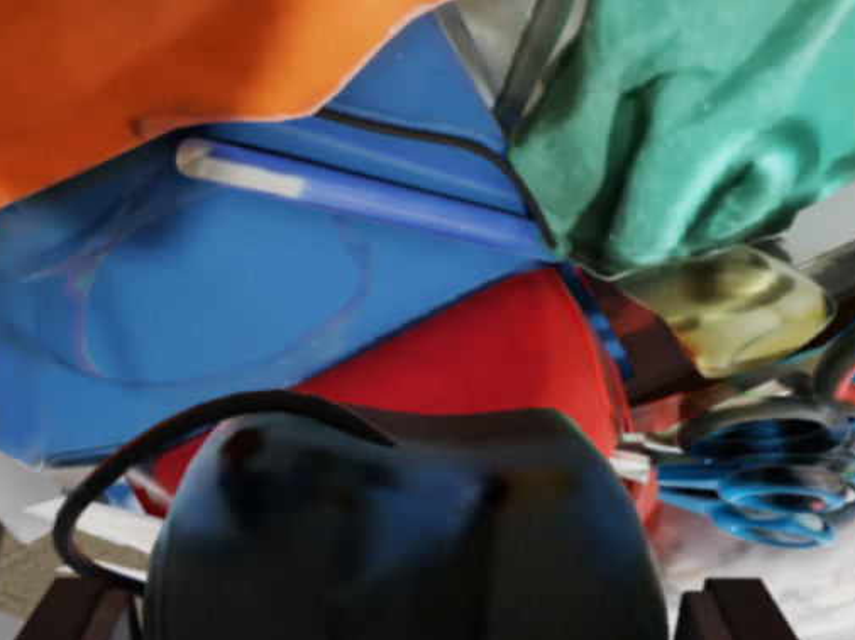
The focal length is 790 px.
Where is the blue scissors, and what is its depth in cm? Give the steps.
Pixel: (781, 518)
Endpoints: (657, 499), (836, 509)
Size in pixels = √((836 - 657)² + (509 - 499)²) = 179 px
Physical size ≈ 5.4 cm
Distance from the camera = focal length × physical size / size in pixels = 790 × 5.4 / 179 = 23.8 cm
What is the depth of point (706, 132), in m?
0.220
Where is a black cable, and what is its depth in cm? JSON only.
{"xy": [115, 469], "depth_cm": 8.8}
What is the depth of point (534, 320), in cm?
27.8
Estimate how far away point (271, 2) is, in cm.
17.5
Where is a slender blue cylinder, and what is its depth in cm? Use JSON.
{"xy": [253, 166], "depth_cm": 23.4}
